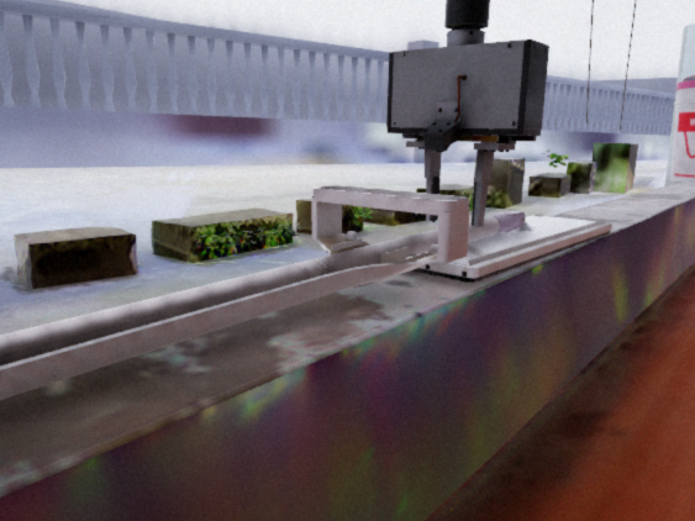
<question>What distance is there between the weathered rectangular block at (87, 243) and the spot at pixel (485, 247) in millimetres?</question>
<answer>982</answer>
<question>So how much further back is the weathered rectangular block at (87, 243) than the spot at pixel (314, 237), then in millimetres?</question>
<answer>728</answer>
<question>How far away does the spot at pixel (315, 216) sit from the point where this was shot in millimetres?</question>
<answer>522</answer>
